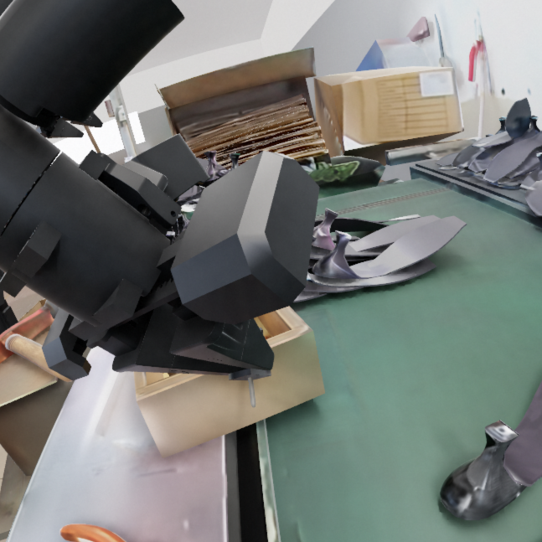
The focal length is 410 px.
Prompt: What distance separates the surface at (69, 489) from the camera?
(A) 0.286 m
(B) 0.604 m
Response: (A) 0.286 m

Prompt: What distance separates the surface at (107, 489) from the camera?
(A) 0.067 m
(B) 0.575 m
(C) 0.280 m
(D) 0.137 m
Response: (C) 0.280 m

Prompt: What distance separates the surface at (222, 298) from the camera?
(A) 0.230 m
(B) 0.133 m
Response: (B) 0.133 m

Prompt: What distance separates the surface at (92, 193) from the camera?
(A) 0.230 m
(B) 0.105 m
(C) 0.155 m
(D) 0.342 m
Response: (C) 0.155 m

